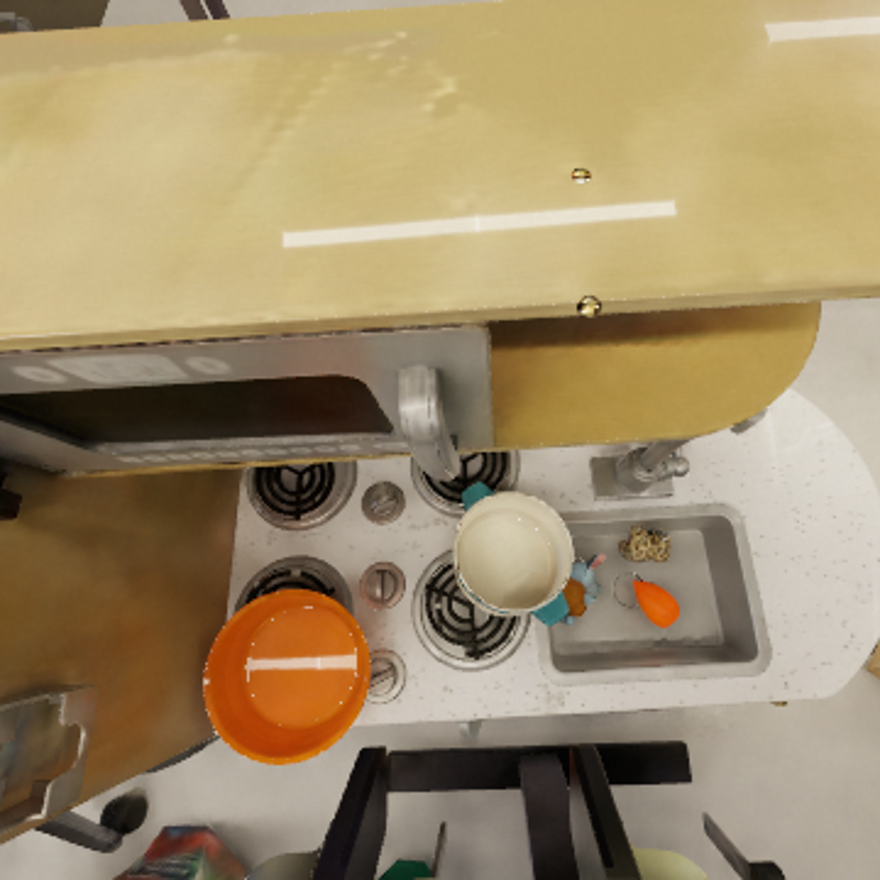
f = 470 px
Width across the white pot seen at (521,558), please. A rough figure will do. Spell it out. five inches
Say the depth of the white pot seen at (521,558). A rough figure will do. Spell it out. twenty-one inches
Which one's nearer, the microwave door seen at (282,407) or the orange bowl? the microwave door
How far does the microwave door seen at (282,407) sit from the orange bowl seen at (272,702)? A rough figure will do. Spell it out. fifteen inches
